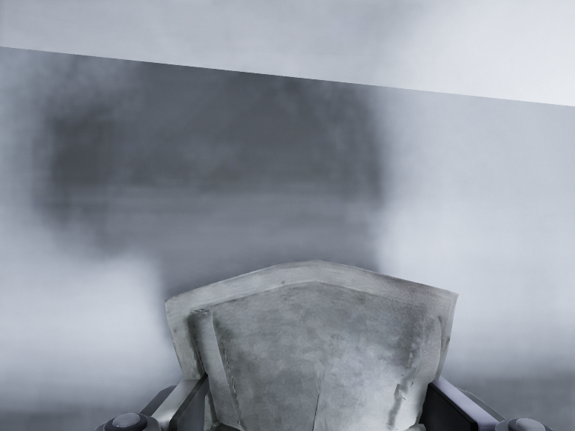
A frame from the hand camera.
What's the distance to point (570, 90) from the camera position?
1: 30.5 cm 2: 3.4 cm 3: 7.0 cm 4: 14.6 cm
3: 7.0 cm
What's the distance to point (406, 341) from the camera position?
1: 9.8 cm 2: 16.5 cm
1: 9.8 cm
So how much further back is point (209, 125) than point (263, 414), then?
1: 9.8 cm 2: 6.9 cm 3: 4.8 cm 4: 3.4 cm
3: 4.8 cm
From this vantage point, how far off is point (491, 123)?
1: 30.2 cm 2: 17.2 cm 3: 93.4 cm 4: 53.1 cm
2: 17.2 cm
